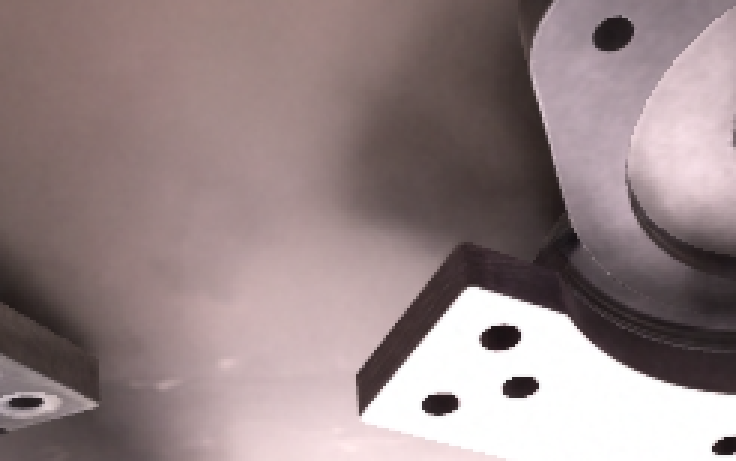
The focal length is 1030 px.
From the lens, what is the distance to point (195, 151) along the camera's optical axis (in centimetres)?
27.9

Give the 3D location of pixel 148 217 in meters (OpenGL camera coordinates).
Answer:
(-0.064, 0.004, -0.295)

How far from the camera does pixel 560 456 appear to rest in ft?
1.039

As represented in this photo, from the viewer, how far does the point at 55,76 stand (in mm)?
260

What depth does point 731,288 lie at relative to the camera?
0.985 feet

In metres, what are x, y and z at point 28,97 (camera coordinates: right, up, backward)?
(-0.088, 0.034, -0.263)

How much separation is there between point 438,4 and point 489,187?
0.062 metres

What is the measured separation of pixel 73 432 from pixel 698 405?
0.215 meters

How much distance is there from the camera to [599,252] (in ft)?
0.940

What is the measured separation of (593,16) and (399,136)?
0.066m

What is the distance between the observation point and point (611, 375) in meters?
0.289

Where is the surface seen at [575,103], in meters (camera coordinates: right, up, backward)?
(0.049, 0.030, -0.250)

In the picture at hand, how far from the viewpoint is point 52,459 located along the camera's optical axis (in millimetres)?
378

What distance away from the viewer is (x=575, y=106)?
0.822ft

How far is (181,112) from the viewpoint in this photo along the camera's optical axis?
27.0cm
